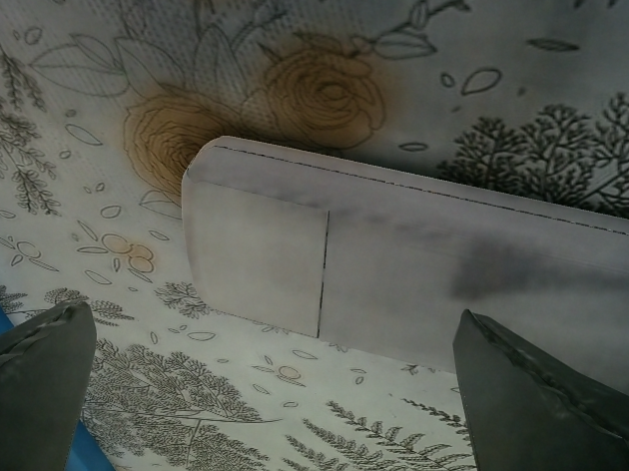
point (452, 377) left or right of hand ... right
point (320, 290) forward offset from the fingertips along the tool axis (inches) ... 0.7
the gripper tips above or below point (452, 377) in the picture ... above
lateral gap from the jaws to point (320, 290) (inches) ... 0.4 to the right
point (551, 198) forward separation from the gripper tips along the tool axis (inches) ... 0.9
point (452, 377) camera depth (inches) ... 8.4
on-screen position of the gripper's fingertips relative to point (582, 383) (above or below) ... above
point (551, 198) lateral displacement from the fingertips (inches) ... 2.3 to the right
